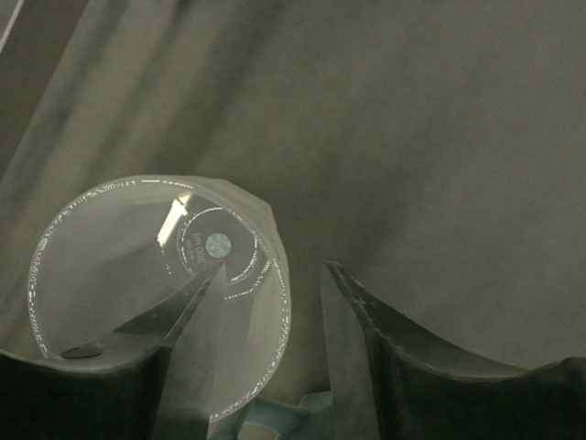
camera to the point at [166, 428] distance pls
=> 7.2 centimeters.
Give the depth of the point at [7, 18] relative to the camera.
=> 20.8 centimeters.
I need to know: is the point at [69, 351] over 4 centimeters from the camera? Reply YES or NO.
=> YES.
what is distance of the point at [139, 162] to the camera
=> 21.7 centimeters.
